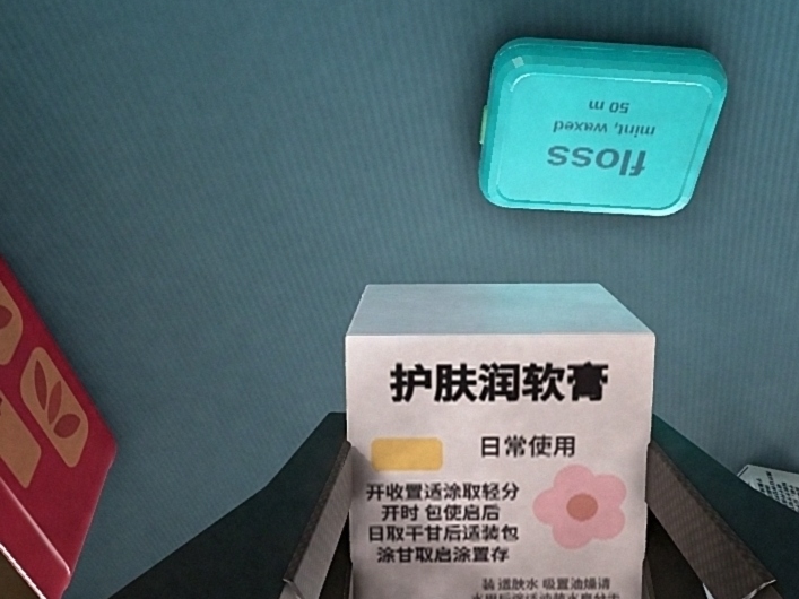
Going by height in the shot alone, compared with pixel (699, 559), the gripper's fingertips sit higher.
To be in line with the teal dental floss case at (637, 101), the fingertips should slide 3.5 centimetres to the right.
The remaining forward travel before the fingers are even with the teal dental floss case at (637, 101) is 7.4 centimetres.
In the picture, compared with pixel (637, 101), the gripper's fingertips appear lower.
